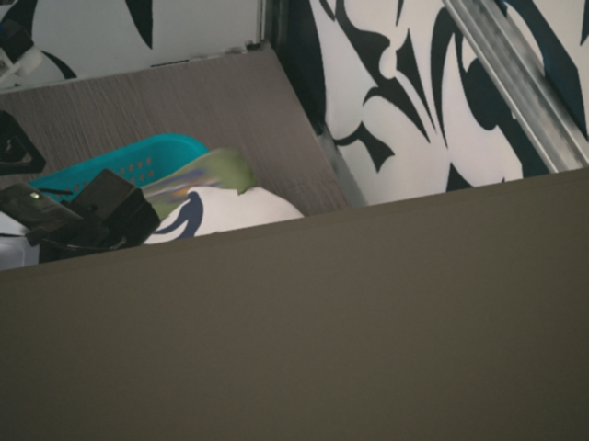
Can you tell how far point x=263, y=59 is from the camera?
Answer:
~2.68 metres
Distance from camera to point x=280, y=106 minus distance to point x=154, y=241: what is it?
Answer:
~0.36 metres
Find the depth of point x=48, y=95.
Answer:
~2.62 metres
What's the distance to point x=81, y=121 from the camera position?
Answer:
~2.58 metres
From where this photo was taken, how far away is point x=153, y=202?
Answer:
~2.32 metres
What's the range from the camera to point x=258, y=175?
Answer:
~2.53 metres
